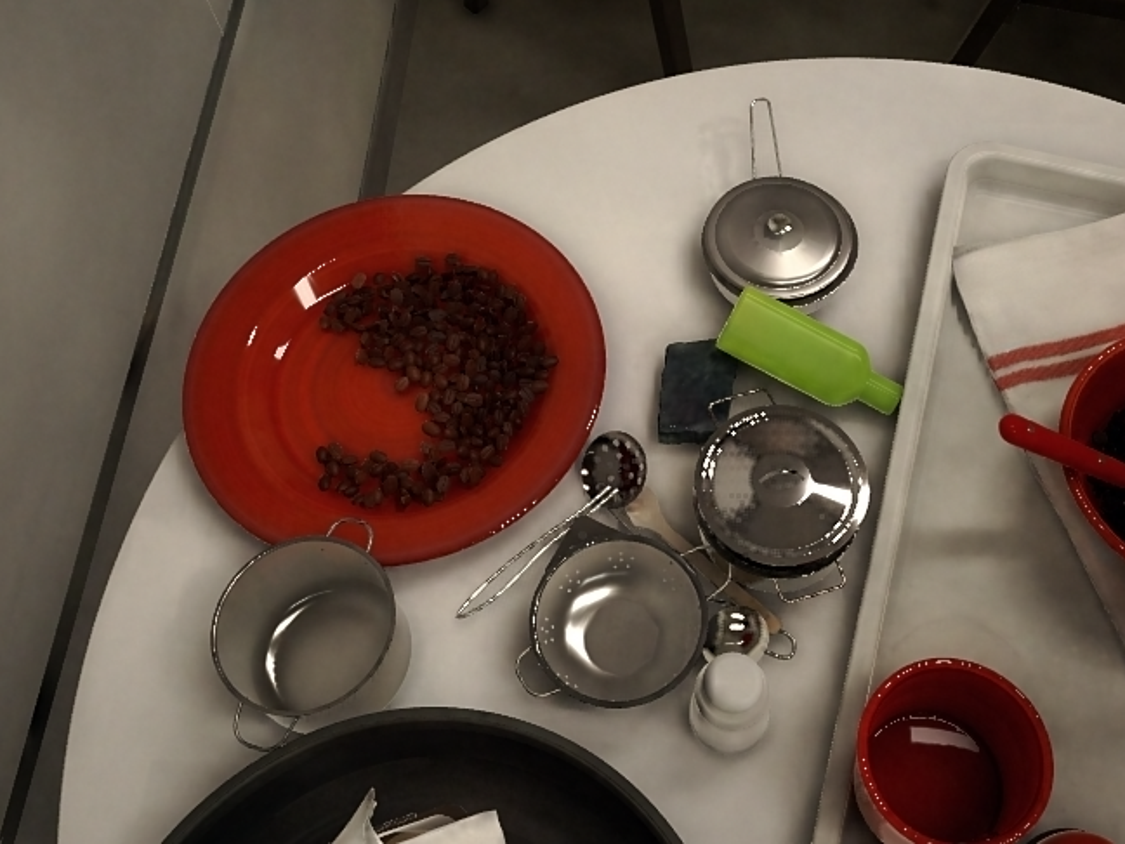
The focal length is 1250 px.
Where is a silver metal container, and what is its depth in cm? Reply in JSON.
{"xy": [273, 652], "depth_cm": 70.3}
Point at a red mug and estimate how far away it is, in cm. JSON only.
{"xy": [952, 758], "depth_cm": 65.9}
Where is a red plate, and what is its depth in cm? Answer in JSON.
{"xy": [276, 393], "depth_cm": 78.3}
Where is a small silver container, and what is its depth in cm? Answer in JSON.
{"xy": [587, 606], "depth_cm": 70.4}
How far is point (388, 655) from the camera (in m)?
0.65
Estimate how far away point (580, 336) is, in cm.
77.7
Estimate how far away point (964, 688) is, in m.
0.63
